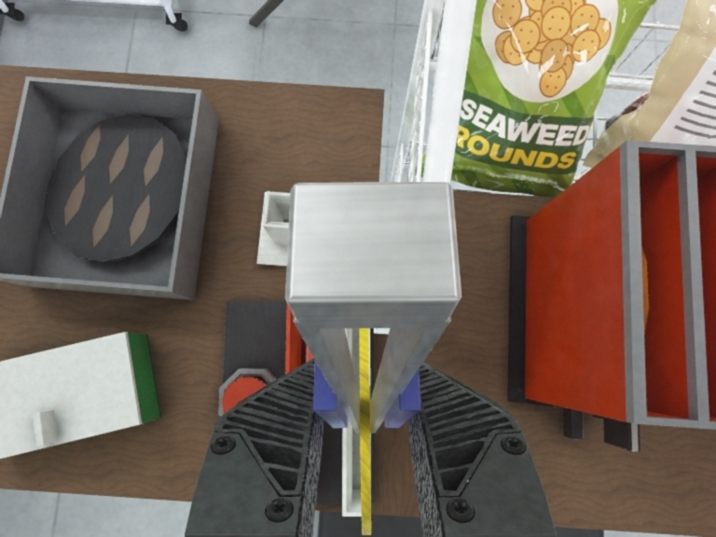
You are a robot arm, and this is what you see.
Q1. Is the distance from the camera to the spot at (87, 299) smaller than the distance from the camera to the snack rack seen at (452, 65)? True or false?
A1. False.

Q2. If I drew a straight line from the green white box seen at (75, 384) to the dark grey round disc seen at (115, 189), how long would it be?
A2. 178 millimetres.

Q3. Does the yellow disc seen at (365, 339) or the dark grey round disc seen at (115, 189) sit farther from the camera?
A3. The dark grey round disc.

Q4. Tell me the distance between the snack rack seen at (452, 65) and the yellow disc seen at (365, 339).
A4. 160 millimetres.

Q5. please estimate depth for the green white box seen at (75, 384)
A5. 412 millimetres.

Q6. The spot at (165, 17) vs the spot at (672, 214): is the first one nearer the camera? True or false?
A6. False.

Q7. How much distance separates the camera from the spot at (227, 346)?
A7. 460 millimetres.

